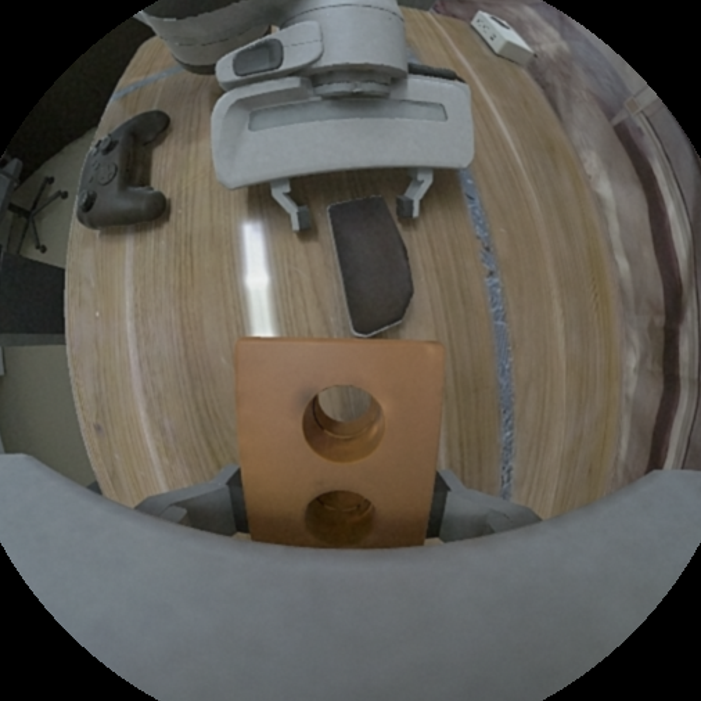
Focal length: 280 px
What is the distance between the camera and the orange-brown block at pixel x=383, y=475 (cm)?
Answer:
6.5 centimetres.
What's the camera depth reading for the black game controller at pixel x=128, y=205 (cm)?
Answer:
16.4 centimetres.
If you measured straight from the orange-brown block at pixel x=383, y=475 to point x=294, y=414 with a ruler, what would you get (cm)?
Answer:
2.8 centimetres.
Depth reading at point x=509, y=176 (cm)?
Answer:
24.1 centimetres.
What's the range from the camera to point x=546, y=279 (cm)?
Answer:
24.9 centimetres.
